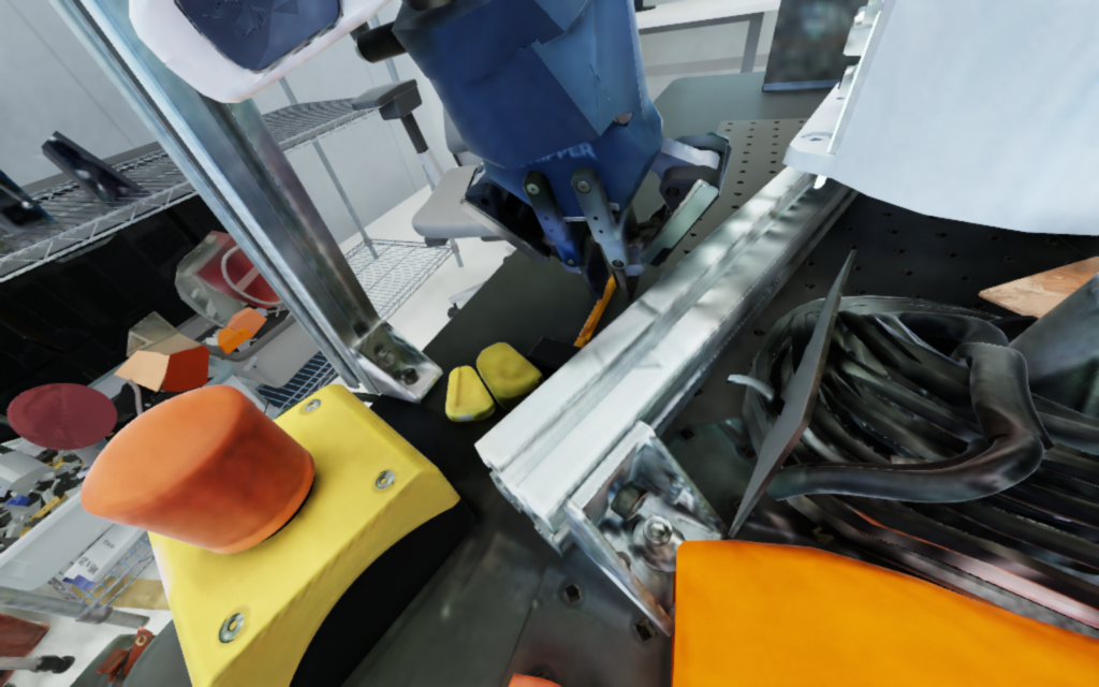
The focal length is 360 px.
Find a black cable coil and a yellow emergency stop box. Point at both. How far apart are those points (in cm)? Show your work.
Black cable coil: at (947, 466), depth ~ 8.8 cm
Yellow emergency stop box: at (240, 555), depth ~ 11.0 cm
Gap across the image ~ 19.3 cm
Depth gap = 11.0 - 8.8 = 2.2 cm
Total distance = sqrt(gap across the image**2 + depth gap**2) = sqrt(19.3**2 + 2.2**2) = 19.4 cm
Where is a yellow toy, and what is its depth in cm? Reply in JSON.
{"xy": [471, 404], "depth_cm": 19.8}
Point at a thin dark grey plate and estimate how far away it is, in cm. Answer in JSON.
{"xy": [795, 423], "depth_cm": 9.1}
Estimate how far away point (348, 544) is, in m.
0.109
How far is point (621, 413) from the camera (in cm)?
13.1
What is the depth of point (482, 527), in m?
0.161
